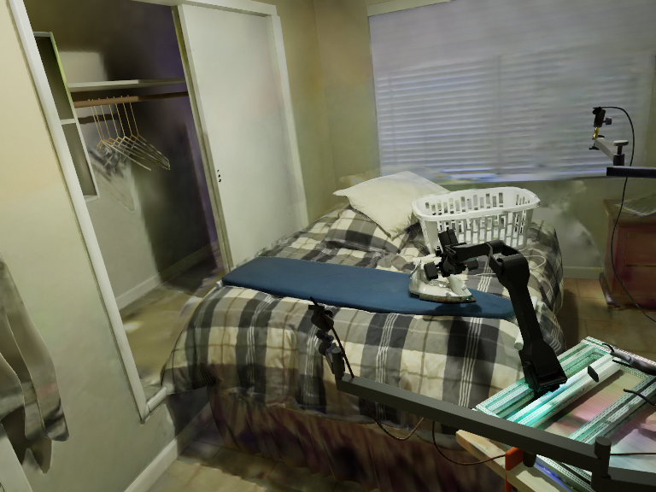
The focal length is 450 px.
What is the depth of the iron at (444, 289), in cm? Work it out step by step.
Physical size ≈ 25.2 cm
Edge pixels: (411, 278), (475, 299)
Apparent size = √((475 − 411)² + (299 − 278)²) = 67 px
Depth = focal length × physical size ÷ apparent size = 450 × 25.2 ÷ 67 = 169.3 cm
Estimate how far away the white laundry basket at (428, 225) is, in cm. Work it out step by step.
Physical size ≈ 52.5 cm
Edge pixels: (421, 223), (532, 217)
Apparent size = √((532 − 421)² + (223 − 217)²) = 111 px
Depth = focal length × physical size ÷ apparent size = 450 × 52.5 ÷ 111 = 212.8 cm
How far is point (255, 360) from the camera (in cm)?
183.4
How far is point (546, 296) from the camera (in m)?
1.934
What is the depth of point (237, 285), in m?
2.128
